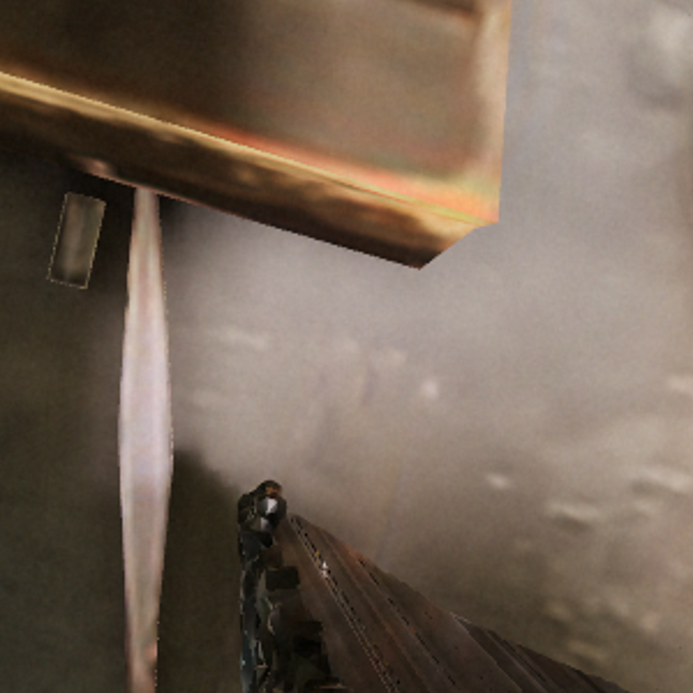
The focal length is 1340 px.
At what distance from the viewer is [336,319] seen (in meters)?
0.123

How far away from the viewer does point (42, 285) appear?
11.9 cm

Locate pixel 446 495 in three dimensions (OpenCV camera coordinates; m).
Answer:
(0.009, 0.014, 0.126)

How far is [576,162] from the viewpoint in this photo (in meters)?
0.124

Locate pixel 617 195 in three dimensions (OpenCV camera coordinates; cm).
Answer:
(2.4, -1.3, 12.4)

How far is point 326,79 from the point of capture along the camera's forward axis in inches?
4.03

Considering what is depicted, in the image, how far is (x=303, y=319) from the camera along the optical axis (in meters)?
0.122

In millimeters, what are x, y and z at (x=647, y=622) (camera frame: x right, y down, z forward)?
(29, 26, 130)

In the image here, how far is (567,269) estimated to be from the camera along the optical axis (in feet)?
0.409

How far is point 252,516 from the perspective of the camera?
3.45 inches

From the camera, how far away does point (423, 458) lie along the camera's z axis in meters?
0.125

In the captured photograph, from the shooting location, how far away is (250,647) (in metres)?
0.082
